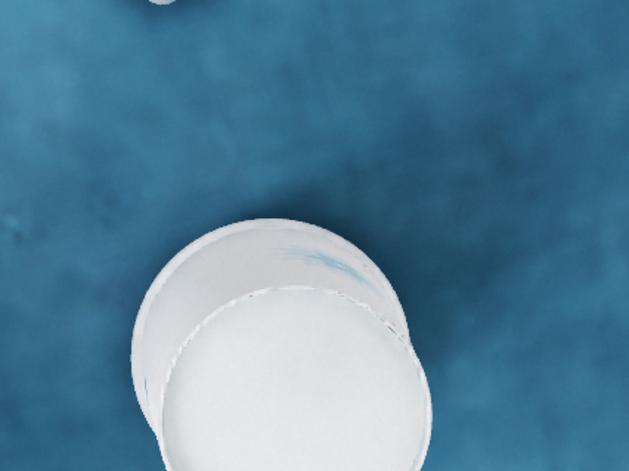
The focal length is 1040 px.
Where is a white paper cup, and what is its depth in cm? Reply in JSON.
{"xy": [256, 406], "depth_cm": 20.3}
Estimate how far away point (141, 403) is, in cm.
27.6
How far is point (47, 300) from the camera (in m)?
0.270
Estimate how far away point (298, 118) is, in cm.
27.5
